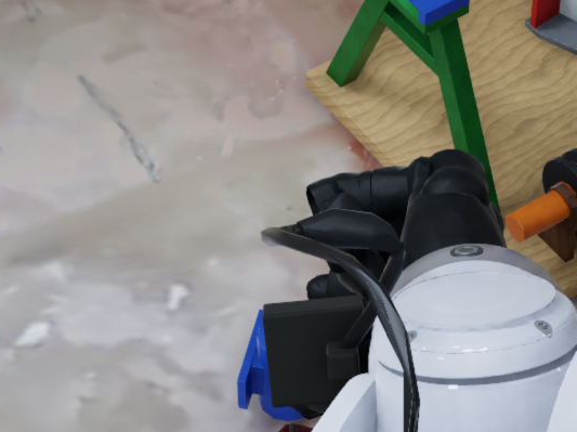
* **viewer distance to the pulley axle (m):** 1.27
* **approx. length of the pulley axle (m):** 0.03
